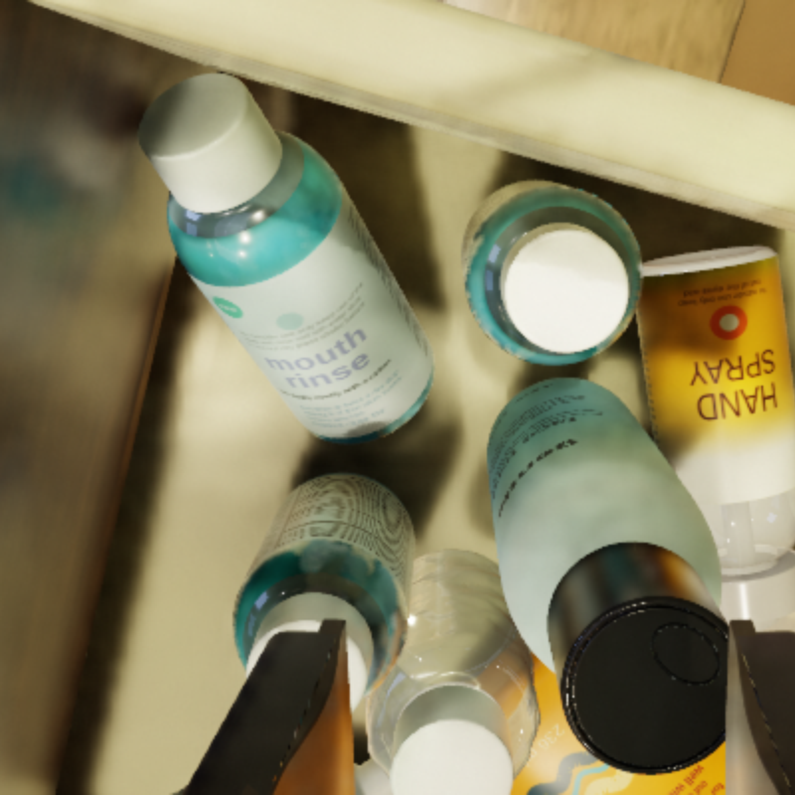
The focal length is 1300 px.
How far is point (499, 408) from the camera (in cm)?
32.8
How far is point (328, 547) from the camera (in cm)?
26.4
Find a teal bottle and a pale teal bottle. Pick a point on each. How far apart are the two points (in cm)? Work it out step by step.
Teal bottle: pixel (320, 299), depth ≈ 26.2 cm
Pale teal bottle: pixel (537, 450), depth ≈ 25.9 cm
Gap across the image ≈ 5.3 cm
Depth gap = 26.2 - 25.9 = 0.3 cm
Straight-line distance = √(gap across the image² + depth gap²) = √(5.3² + 0.3²) = 5.3 cm
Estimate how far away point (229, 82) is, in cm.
24.4
